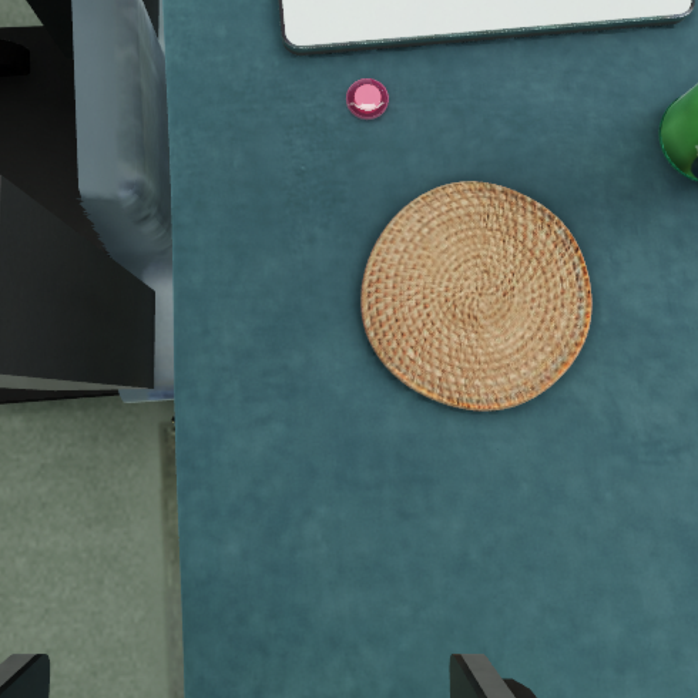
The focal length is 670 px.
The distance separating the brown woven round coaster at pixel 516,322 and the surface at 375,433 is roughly 5 inches.
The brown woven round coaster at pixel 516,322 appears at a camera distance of 18 inches.
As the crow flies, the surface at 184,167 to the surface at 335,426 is 8 inches.
